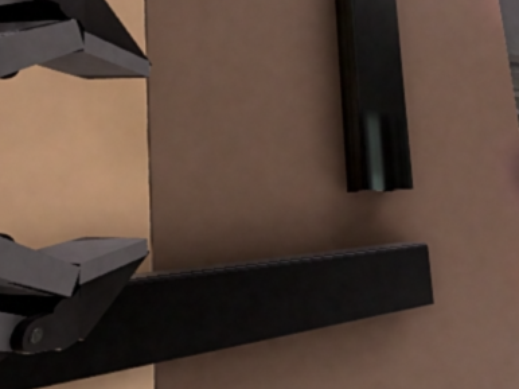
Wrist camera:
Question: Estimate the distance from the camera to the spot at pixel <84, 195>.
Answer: about 199 millimeters

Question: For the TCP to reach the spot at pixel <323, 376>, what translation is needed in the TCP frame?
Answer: 71 millimeters to the right; 130 millimeters down; 92 millimeters forward

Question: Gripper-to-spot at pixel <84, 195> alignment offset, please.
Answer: 44 millimeters to the left; 19 millimeters down

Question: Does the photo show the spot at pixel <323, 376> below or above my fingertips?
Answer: below

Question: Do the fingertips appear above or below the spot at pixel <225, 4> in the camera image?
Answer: below

